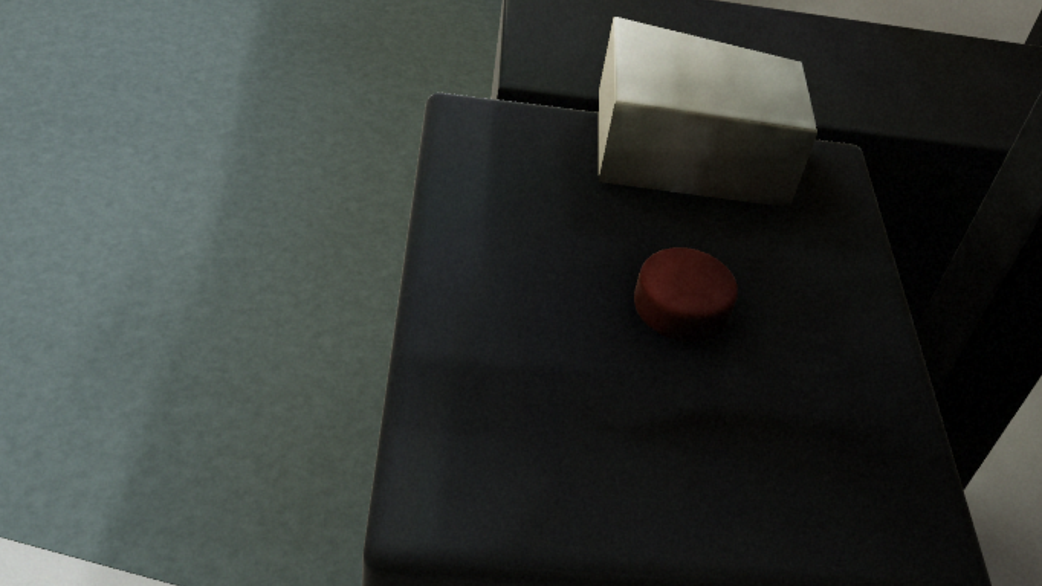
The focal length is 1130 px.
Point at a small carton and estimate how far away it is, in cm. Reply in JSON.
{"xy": [712, 141], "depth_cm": 58.5}
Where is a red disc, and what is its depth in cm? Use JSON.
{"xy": [703, 284], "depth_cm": 53.6}
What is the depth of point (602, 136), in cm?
60.8
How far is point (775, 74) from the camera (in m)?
0.609
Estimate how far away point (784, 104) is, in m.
0.590
